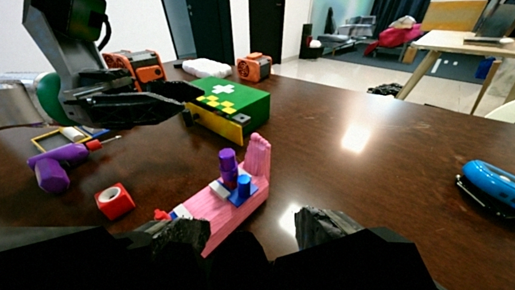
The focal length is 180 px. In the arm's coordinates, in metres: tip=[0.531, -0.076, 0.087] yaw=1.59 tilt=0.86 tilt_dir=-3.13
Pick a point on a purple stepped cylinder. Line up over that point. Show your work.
Purple stepped cylinder: at (227, 169)
Where the gripper would land: (254, 285)
Offset right in the picture ≈ -0.026 m
Offset up in the picture ≈ 0.071 m
Picture right, in the arm's axes = (cos(yaw), sin(yaw)) = (cos(1.59), sin(1.59)) = (-0.019, 1.000)
Picture up, in the arm's axes = (-sin(yaw), cos(yaw)) = (-1.000, -0.019)
Move = offset right × picture right + offset up × picture up = -0.026 × (-0.019, 1.000) + 0.071 × (-1.000, -0.019) = (-0.071, -0.027) m
New position = tip + move = (0.531, -0.076) + (-0.071, -0.027) = (0.460, -0.103) m
Length of the move = √((-0.071)² + (-0.027)²) = 0.076 m
Lined up before the move (within 0.02 m)? 0.076 ≥ 0.02, so no
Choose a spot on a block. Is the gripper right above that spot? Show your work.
Block: at (117, 203)
Where the gripper would land: (254, 285)
Offset right in the picture ≈ -0.153 m
Offset up in the picture ≈ 0.068 m
Picture right, in the arm's axes = (cos(yaw), sin(yaw)) = (cos(1.59), sin(1.59)) = (-0.019, 1.000)
Picture up, in the arm's axes = (-sin(yaw), cos(yaw)) = (-1.000, -0.019)
Move = offset right × picture right + offset up × picture up = -0.153 × (-0.019, 1.000) + 0.068 × (-1.000, -0.019) = (-0.065, -0.154) m
New position = tip + move = (0.531, -0.076) + (-0.065, -0.154) = (0.466, -0.230) m
Length of the move = √((-0.065)² + (-0.154)²) = 0.167 m
Lined up (within 0.02 m)? 0.167 ≥ 0.02, so no
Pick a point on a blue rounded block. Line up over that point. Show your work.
Blue rounded block: at (501, 187)
Where the gripper would land: (254, 285)
Offset right in the picture ≈ 0.268 m
Offset up in the picture ≈ 0.078 m
Picture right, in the arm's axes = (cos(yaw), sin(yaw)) = (cos(1.59), sin(1.59)) = (-0.019, 1.000)
Picture up, in the arm's axes = (-sin(yaw), cos(yaw)) = (-1.000, -0.019)
Move = offset right × picture right + offset up × picture up = 0.268 × (-0.019, 1.000) + 0.078 × (-1.000, -0.019) = (-0.083, 0.267) m
New position = tip + move = (0.531, -0.076) + (-0.083, 0.267) = (0.448, 0.191) m
Length of the move = √((-0.083)² + 0.267²) = 0.280 m
Lined up before the move (within 0.02 m)? 0.280 ≥ 0.02, so no
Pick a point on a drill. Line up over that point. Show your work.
Drill: at (47, 180)
Where the gripper would land: (254, 285)
Offset right in the picture ≈ -0.252 m
Offset up in the picture ≈ 0.097 m
Picture right, in the arm's axes = (cos(yaw), sin(yaw)) = (cos(1.59), sin(1.59)) = (-0.019, 1.000)
Picture up, in the arm's axes = (-sin(yaw), cos(yaw)) = (-1.000, -0.019)
Move = offset right × picture right + offset up × picture up = -0.252 × (-0.019, 1.000) + 0.097 × (-1.000, -0.019) = (-0.092, -0.254) m
New position = tip + move = (0.531, -0.076) + (-0.092, -0.254) = (0.439, -0.330) m
Length of the move = √((-0.092)² + (-0.254)²) = 0.270 m
Lined up before the move (within 0.02 m)? 0.270 ≥ 0.02, so no
